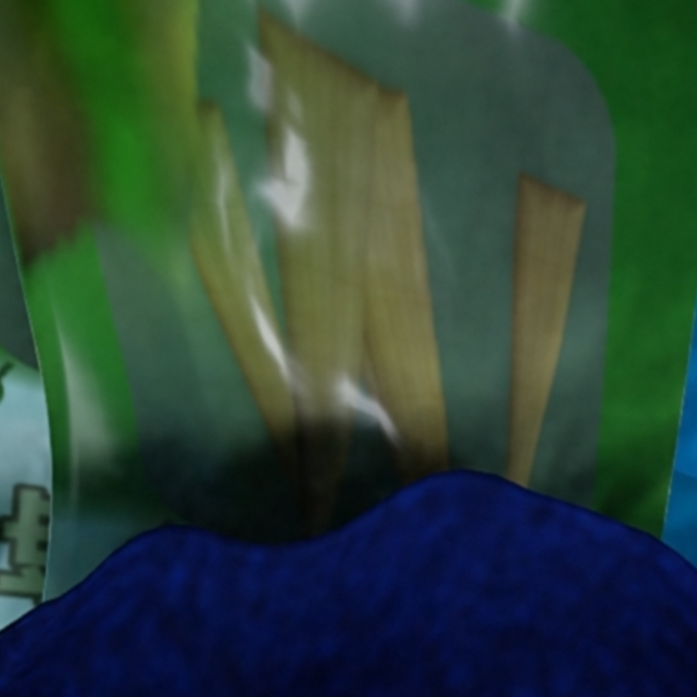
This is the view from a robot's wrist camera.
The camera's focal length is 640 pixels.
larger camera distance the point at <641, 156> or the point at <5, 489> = point at <5, 489>
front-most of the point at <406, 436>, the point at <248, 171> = point at <248, 171>
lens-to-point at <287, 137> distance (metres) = 0.07
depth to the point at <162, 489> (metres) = 0.12
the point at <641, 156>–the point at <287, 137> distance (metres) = 0.05
